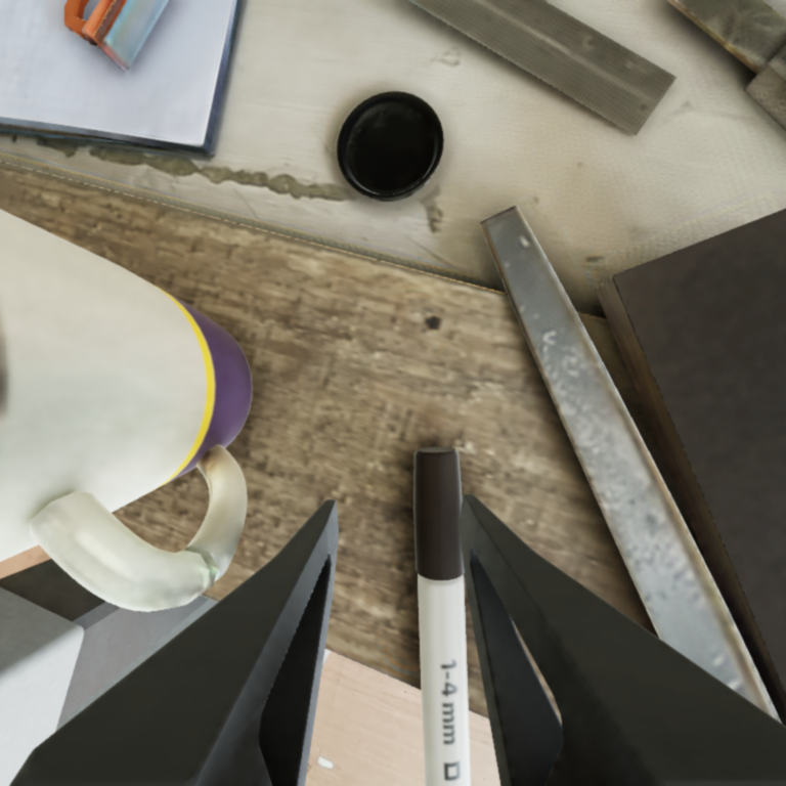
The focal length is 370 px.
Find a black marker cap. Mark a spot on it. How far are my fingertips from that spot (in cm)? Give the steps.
Where the fingertips would meet: pixel (398, 514), depth ≈ 11.3 cm
Black marker cap: pixel (441, 552), depth ≈ 12.7 cm
Forward = object depth - fingertip depth = 12.7 - 11.3 = 1.4 cm
Right of the fingertips ≈ 1.5 cm
Down from the fingertips ≈ 1.8 cm
Straight-line distance = sqrt(forward^2 + right^2 + down^2) = sqrt(1.4^2 + 1.5^2 + 1.8^2) = 2.7 cm
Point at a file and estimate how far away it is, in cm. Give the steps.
Pixel: (666, 574)
Opposite edges: (592, 490), (653, 461)
Size in pixels = sqrt((653 - 592)^2 + (490 - 461)^2) = 68 px
Physical size ≈ 2.2 cm
Distance = focal length * physical size / size in pixels = 370 * 2.2 / 68 = 12.0 cm
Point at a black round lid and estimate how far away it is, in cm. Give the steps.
Pixel: (407, 148)
Opposite edges: (365, 195), (415, 95)
Size in pixels = sqrt((415 - 365)^2 + (195 - 95)^2) = 112 px
Physical size ≈ 4.6 cm
Distance = focal length * physical size / size in pixels = 370 * 4.6 / 112 = 15.2 cm
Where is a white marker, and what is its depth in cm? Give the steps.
Pixel: (451, 740)
Opposite edges: (420, 680), (467, 678)
Size in pixels = sqrt((467 - 420)^2 + (680 - 678)^2) = 47 px
Physical size ≈ 1.6 cm
Distance = focal length * physical size / size in pixels = 370 * 1.6 / 47 = 12.6 cm
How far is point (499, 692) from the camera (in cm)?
8.0
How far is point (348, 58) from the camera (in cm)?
17.0
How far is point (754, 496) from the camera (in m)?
0.114
